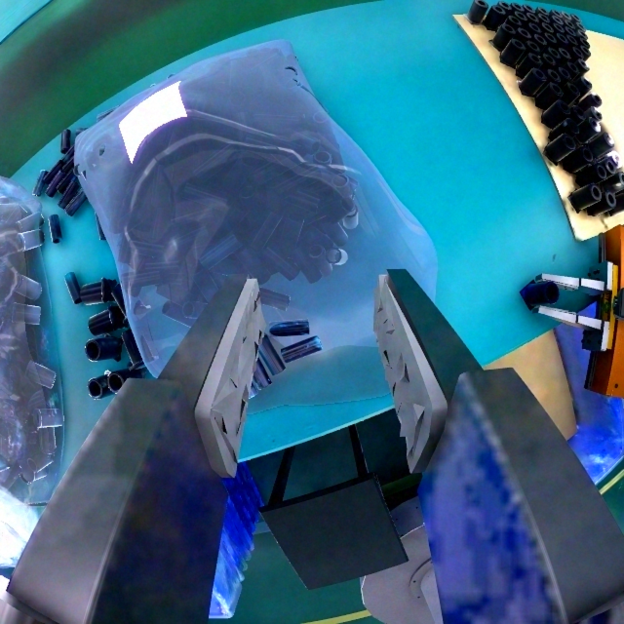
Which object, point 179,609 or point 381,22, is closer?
point 179,609

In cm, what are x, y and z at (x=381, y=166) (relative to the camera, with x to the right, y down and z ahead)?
(6.1, -12.7, 25.8)

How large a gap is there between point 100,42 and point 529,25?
0.58 m

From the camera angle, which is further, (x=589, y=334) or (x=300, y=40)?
(x=300, y=40)

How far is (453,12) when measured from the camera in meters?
0.26

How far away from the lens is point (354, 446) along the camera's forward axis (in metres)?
0.78

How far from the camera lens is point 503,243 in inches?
9.95

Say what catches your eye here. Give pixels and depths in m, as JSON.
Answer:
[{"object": "flat sheet", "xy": [564, 185], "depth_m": 0.246}, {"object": "dark cylinder", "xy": [314, 347], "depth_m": 0.246}, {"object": "loose cap", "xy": [89, 294], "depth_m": 0.247}]

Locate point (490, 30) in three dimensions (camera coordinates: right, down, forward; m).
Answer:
(0.223, -0.351, 0.251)

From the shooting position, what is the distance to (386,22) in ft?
0.85

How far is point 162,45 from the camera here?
0.917ft

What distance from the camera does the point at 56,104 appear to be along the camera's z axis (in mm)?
286

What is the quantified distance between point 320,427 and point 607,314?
0.28 meters

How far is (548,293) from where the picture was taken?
230mm

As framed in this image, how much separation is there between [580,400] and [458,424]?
2.936ft

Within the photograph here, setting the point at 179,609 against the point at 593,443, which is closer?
the point at 179,609

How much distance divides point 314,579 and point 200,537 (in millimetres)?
806

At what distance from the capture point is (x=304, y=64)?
26.3cm
